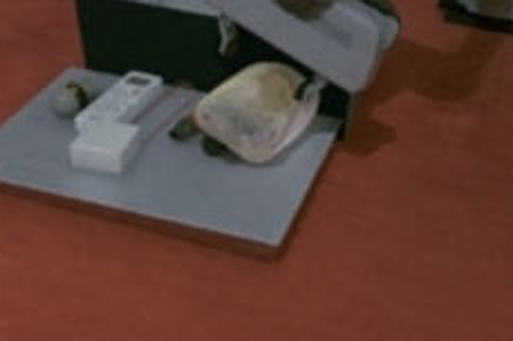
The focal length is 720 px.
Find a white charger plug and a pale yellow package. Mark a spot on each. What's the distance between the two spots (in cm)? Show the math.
White charger plug: pixel (110, 151), depth ≈ 72.0 cm
Pale yellow package: pixel (260, 90), depth ≈ 72.9 cm
Offset across the image ≈ 16.2 cm
Depth offset = 72.9 − 72.0 = 0.9 cm
Distance = √(offset across the image² + depth offset²) = √(16.2² + 0.9²) = 16.2 cm
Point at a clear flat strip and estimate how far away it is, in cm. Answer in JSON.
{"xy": [164, 104], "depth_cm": 79.8}
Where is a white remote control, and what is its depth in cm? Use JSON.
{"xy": [110, 108], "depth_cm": 80.5}
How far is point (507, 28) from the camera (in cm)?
115.2
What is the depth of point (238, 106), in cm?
70.8
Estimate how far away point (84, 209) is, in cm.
71.4
